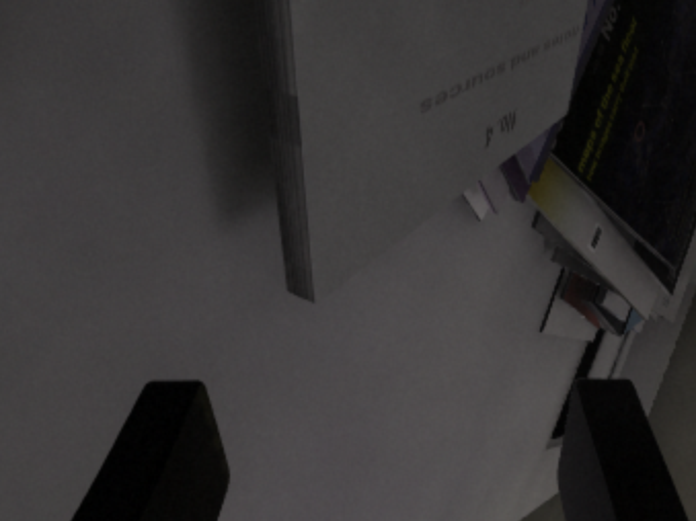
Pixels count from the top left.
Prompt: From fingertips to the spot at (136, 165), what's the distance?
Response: 108 millimeters

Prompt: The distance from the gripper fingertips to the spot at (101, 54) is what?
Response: 112 millimeters

